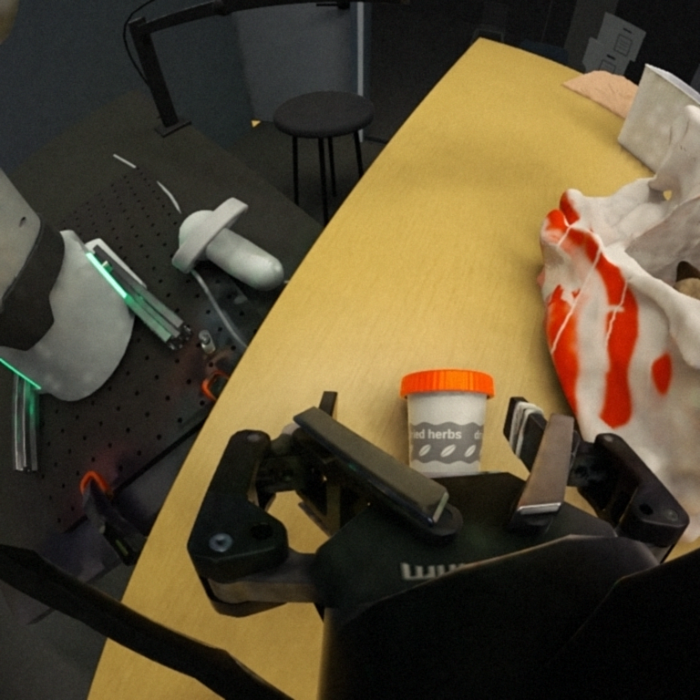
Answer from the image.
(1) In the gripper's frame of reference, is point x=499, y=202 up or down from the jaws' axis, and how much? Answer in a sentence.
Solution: The gripper should go 12.9 cm up.
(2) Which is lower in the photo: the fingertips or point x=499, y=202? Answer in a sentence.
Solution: In the photo, the fingertips appear lower than point x=499, y=202.
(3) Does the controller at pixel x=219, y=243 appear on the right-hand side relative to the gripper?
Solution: No.
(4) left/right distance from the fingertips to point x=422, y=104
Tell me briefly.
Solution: Maybe 4.9 cm right.
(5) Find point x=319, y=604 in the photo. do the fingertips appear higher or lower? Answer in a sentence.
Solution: The fingertips are higher in the photo.
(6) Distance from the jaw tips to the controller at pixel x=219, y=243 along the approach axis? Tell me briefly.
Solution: 14.3 cm in the pointing direction.
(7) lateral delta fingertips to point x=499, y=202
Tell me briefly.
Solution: 9.8 cm right, more or less.
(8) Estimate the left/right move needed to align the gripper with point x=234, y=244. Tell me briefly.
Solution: Close to 15.0 cm left.
